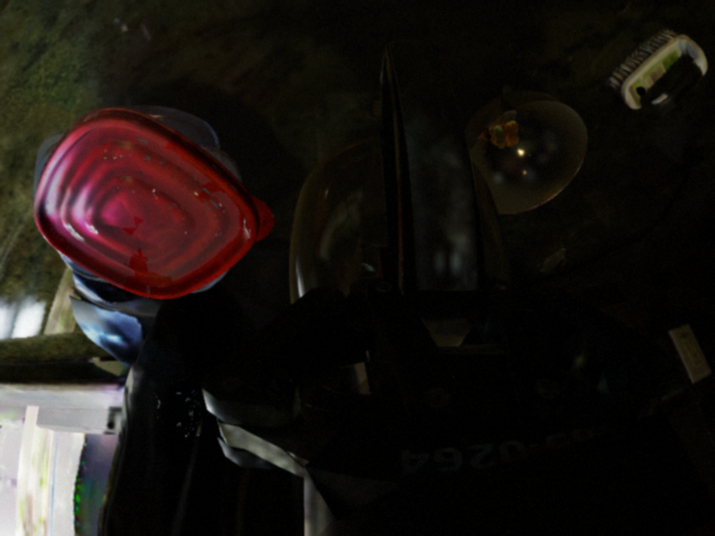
Measured from the camera, point <260, 464> is 9 cm away.
Taking depth into account, point <504, 386> and the red lid located at <148, 238> are 24 cm apart.
From point <447, 418> to point <411, 433> it is 1 cm.
Measured point to point, point <260, 464> and point <686, 417> are 74 cm apart.
Point <686, 417> is at a depth of 44 cm.
Depth comparison of point <504, 386> and the red lid located at <148, 238>: the farther is the red lid located at <148, 238>.
Point <559, 402> is at a depth of 7 cm.
